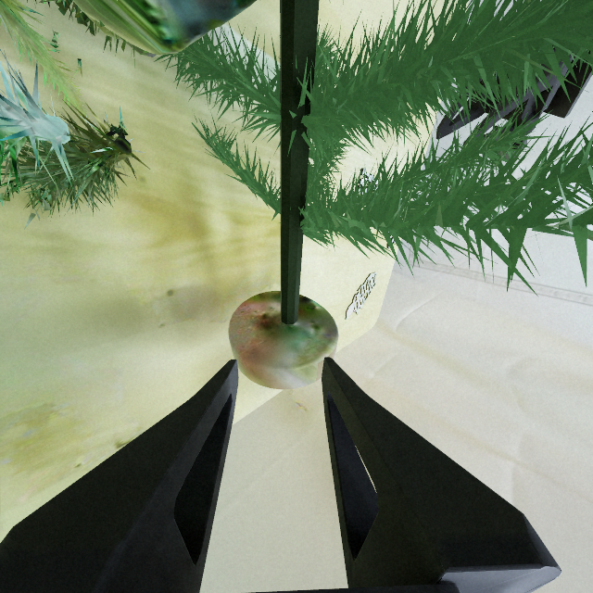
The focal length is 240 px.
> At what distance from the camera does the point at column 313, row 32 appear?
The camera is 2.9 in from the point at column 313, row 32.
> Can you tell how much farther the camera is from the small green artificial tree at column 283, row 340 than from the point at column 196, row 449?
By about 3.2 in.
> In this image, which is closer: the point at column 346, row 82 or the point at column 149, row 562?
The point at column 149, row 562 is closer to the camera.
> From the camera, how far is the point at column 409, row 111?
Its depth is about 3.0 in.
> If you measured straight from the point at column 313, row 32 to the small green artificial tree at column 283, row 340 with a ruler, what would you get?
Somewhere around 5.1 in.
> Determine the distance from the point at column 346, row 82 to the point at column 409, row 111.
Close to 0.9 in.
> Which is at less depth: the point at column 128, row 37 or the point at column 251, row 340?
I'd say the point at column 128, row 37.
